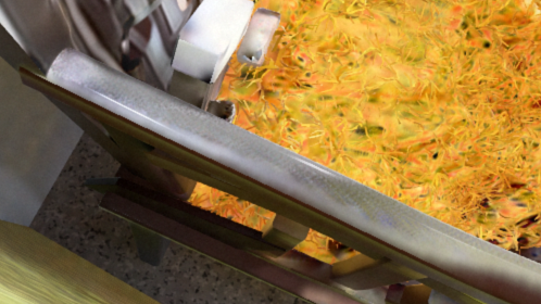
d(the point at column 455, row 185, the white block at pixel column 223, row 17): 0.267m.
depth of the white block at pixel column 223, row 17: 0.402m.
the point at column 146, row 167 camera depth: 0.427m.
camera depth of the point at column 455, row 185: 0.515m.
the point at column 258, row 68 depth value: 0.442m.
